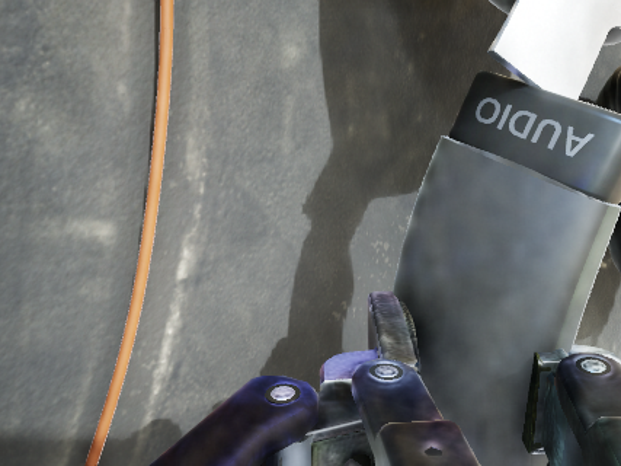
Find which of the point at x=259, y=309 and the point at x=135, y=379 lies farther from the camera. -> The point at x=259, y=309.
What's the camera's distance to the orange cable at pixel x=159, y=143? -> 16.0 centimetres.
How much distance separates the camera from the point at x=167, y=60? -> 15.7 centimetres.
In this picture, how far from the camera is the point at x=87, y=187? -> 15.6 centimetres.
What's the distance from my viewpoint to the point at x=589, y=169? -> 12.4 centimetres.
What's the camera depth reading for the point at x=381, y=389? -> 11.6 centimetres.
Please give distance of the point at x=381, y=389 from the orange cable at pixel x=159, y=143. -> 8.0 centimetres.
